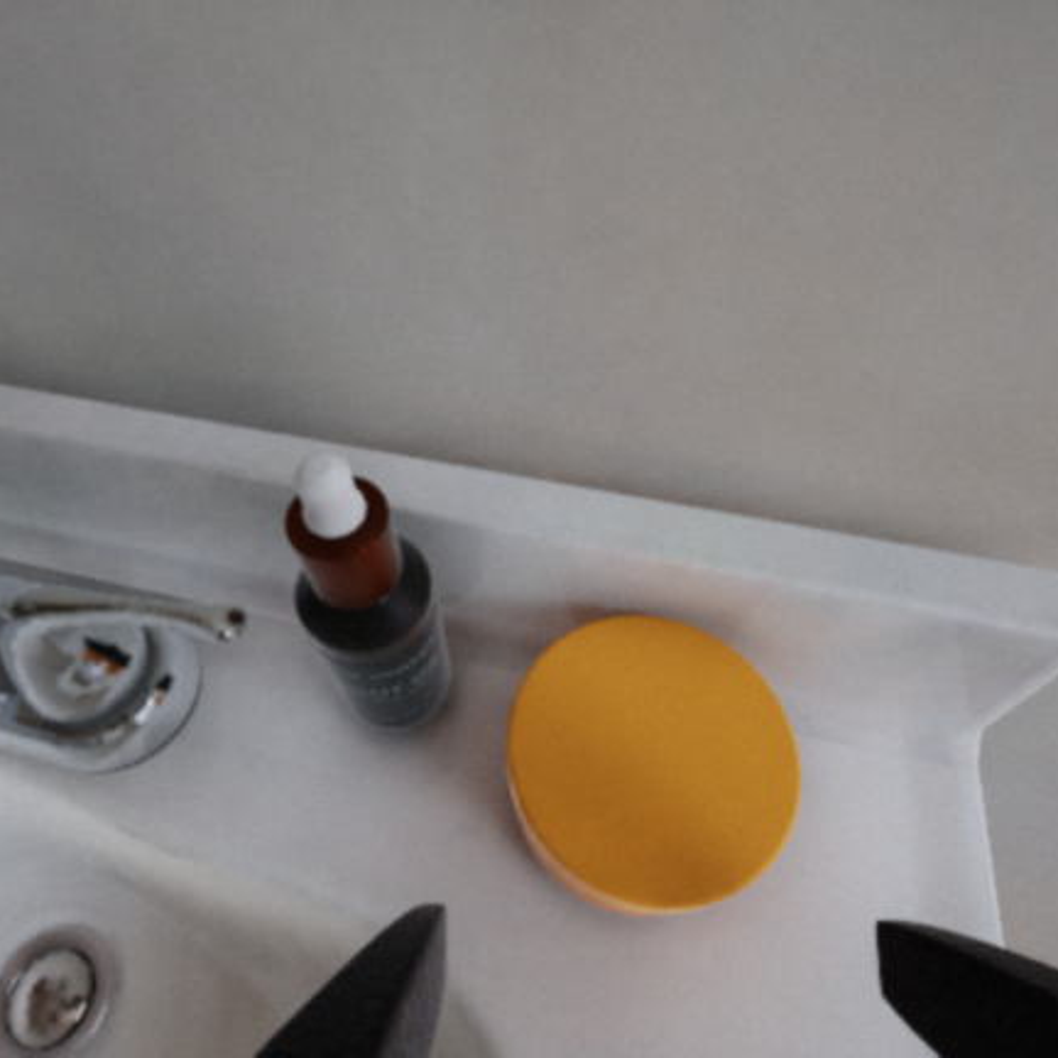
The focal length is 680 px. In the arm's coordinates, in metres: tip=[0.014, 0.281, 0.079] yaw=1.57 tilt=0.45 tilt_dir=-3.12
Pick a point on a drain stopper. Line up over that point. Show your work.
Drain stopper: at (33, 1010)
Spot straight below the gripper: (617, 955)
Offset right in the picture ≈ -0.229 m
Offset up in the picture ≈ -0.012 m
Picture right, in the arm's axes = (cos(yaw), sin(yaw)) = (cos(1.57), sin(1.57)) = (0.001, 1.000)
Picture up, in the arm's axes = (-sin(yaw), cos(yaw)) = (-1.000, 0.001)
Move = offset right · picture right + offset up · picture up = -0.229 · (0.001, 1.000) + (-0.012) · (-1.000, 0.001) = (0.012, -0.229) m
New position = tip + move = (0.014, 0.281) + (0.012, -0.229) = (0.026, 0.052) m
Distance to move = √(0.012² + (-0.229)²) = 0.229 m
Already lined up (within 0.02 m)? 0.229 ≥ 0.02, so no
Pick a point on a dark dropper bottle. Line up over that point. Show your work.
Dark dropper bottle: at (407, 674)
Spot straight below the gripper: (617, 955)
Offset right in the picture ≈ -0.055 m
Offset up in the picture ≈ 0.064 m
Picture right, in the arm's axes = (cos(yaw), sin(yaw)) = (cos(1.57), sin(1.57)) = (0.001, 1.000)
Picture up, in the arm's axes = (-sin(yaw), cos(yaw)) = (-1.000, 0.001)
Move = offset right · picture right + offset up · picture up = -0.055 · (0.001, 1.000) + 0.064 · (-1.000, 0.001) = (-0.064, -0.055) m
New position = tip + move = (0.014, 0.281) + (-0.064, -0.055) = (-0.050, 0.226) m
Distance to move = √((-0.064)² + (-0.055)²) = 0.084 m
Already lined up (within 0.02 m)? 0.084 ≥ 0.02, so no
